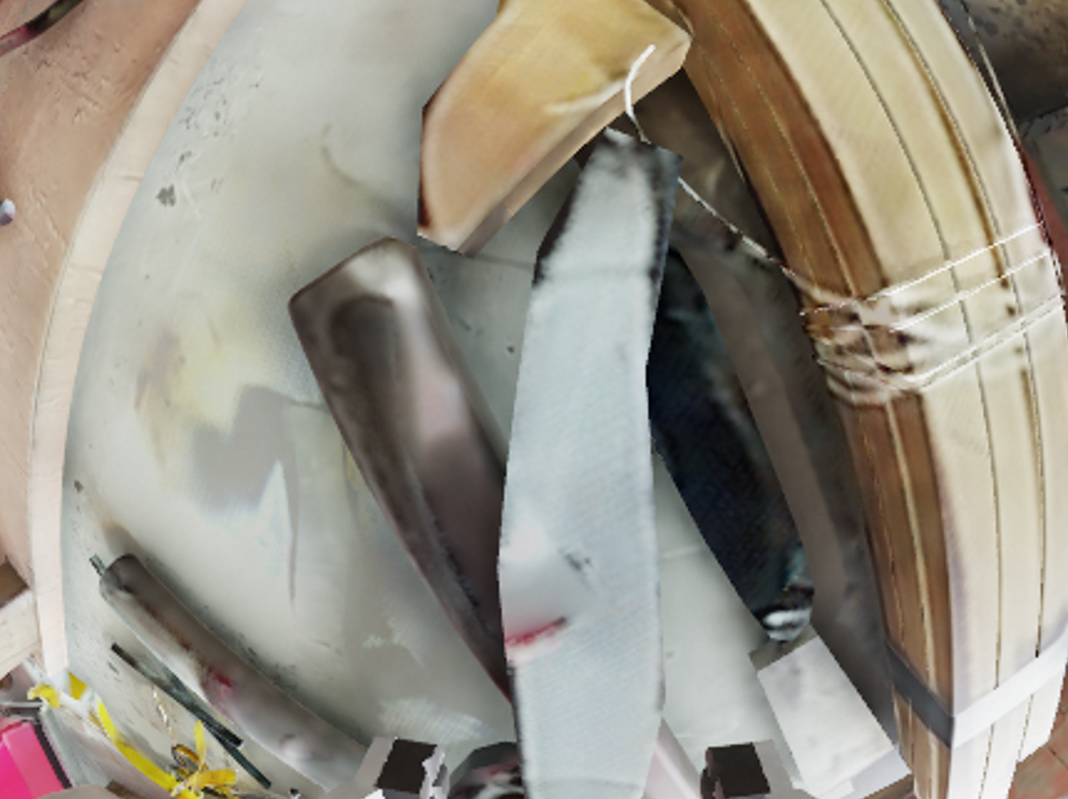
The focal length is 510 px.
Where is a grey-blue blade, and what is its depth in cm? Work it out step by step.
Location: (607, 626)
Endpoints: (504, 509), (655, 514)
Size in the image = sqrt((655 - 504)**2 + (514 - 509)**2) = 151 px
Real size ~ 3.1 cm
Distance = focal length * real size / size in the image = 510 * 3.1 / 151 = 10.5 cm
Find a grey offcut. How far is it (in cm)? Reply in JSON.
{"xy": [828, 755], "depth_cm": 13.2}
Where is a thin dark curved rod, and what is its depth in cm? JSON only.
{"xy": [209, 720], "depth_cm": 13.1}
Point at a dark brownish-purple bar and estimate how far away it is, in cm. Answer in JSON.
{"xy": [453, 480], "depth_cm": 10.0}
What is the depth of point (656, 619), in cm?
10.5
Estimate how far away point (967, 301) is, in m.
0.07
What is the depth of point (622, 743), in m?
0.11
